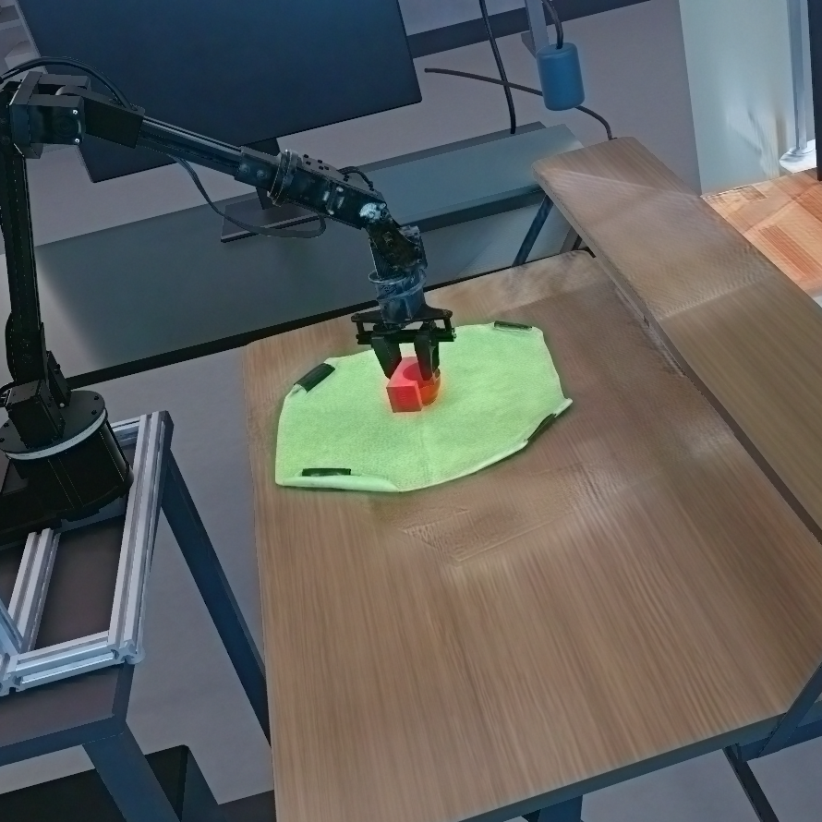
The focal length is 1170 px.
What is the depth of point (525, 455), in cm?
107.8
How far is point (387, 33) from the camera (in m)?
1.87
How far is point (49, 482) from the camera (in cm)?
105.2
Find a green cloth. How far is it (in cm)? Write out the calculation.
Pixel: (468, 419)
Edges: (277, 446), (558, 379)
Apparent size = √((558 − 277)² + (446 − 379)²) = 289 px
True size ≈ 29.1 cm
Distance from the camera = focal length × true size / apparent size = 1170 × 29.1 / 289 = 117.8 cm
